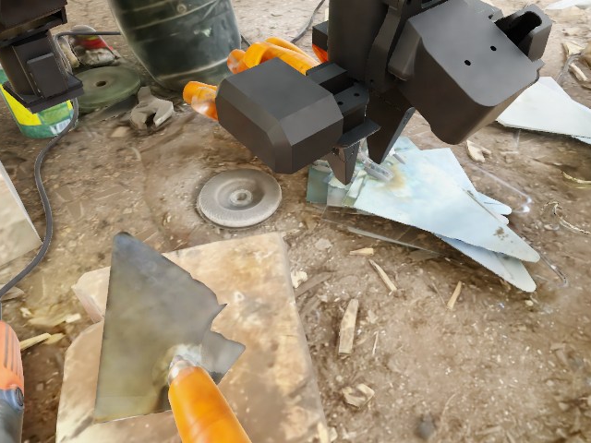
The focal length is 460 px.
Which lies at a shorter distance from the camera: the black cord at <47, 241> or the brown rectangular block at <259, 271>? the brown rectangular block
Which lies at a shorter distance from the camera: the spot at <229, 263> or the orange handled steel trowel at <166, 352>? the orange handled steel trowel at <166, 352>
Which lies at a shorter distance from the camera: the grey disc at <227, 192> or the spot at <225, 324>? the spot at <225, 324>
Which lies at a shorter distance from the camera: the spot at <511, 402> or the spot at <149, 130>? the spot at <511, 402>
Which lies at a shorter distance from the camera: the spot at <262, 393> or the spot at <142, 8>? the spot at <262, 393>
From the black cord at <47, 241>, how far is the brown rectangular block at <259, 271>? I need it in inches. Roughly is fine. 11 inches
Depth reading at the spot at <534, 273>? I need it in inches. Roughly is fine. 18 inches
